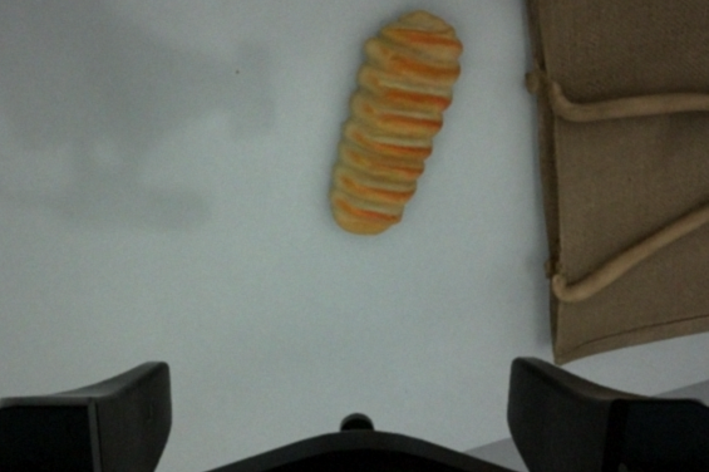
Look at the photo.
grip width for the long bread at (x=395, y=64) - 63 millimeters.
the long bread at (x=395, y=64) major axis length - 159 millimeters.
